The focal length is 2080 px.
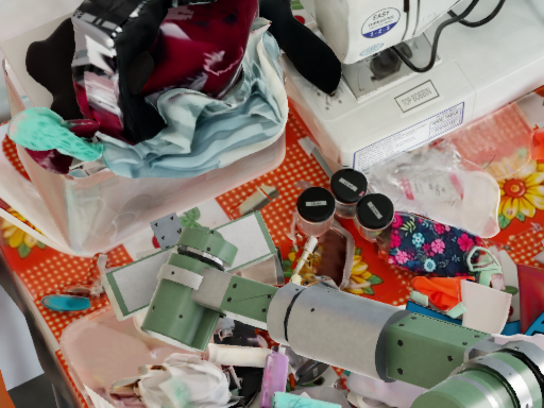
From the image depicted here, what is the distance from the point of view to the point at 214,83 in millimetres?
2060

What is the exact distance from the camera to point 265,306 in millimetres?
1694

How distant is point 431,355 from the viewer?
1597 millimetres

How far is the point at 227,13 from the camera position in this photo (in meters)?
2.075

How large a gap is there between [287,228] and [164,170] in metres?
0.219

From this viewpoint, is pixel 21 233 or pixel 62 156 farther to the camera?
pixel 21 233

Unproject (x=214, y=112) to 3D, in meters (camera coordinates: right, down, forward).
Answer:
(-0.058, -0.091, 2.062)

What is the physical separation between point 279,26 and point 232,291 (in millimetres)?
551

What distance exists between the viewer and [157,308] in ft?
5.713

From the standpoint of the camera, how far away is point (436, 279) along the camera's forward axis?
2.209 metres

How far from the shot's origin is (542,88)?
2.330 metres

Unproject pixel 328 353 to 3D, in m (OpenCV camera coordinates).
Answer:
(0.045, 0.118, 1.647)

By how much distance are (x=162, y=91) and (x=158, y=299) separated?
377mm

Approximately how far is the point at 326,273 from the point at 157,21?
0.342 metres

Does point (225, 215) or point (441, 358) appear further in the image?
point (225, 215)

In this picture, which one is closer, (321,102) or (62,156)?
(62,156)

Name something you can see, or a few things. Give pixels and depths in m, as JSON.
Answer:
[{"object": "dark floral fabric", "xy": [424, 256], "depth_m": 2.216}, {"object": "clear plastic packaging", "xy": [443, 176], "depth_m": 2.255}]

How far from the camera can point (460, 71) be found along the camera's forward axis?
7.338ft
